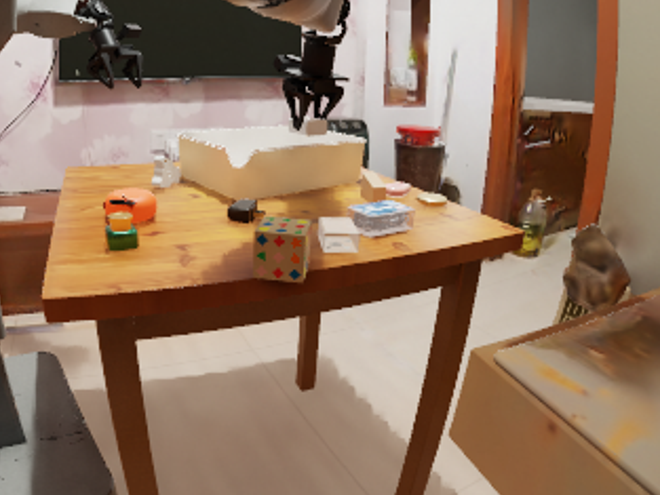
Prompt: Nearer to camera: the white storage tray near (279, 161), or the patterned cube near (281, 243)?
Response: the patterned cube

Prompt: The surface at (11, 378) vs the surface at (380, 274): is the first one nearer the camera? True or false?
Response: false

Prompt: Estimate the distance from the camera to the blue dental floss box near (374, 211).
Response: 682 mm

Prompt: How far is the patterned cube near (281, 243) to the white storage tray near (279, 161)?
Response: 344 mm

